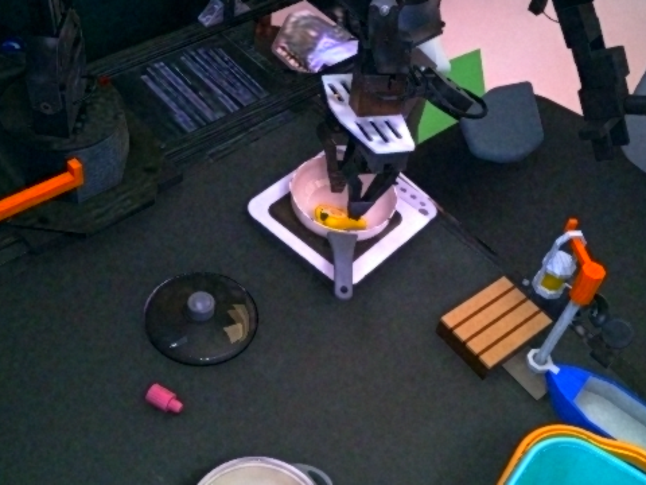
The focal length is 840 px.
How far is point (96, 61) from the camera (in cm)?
104.8
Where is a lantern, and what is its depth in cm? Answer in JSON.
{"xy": [544, 284], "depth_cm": 81.5}
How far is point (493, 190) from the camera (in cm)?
136.5
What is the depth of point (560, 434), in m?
0.690
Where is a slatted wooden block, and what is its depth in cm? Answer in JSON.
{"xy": [501, 319], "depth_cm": 87.9}
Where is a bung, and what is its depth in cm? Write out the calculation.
Pixel: (160, 402)
Opposite edges: (148, 390), (181, 409)
Size in pixels = sqrt((181 - 148)^2 + (409 - 390)^2) = 38 px
Physical size ≈ 3.5 cm
Distance from the camera = focal length * physical size / size in pixels = 840 * 3.5 / 38 = 77.4 cm
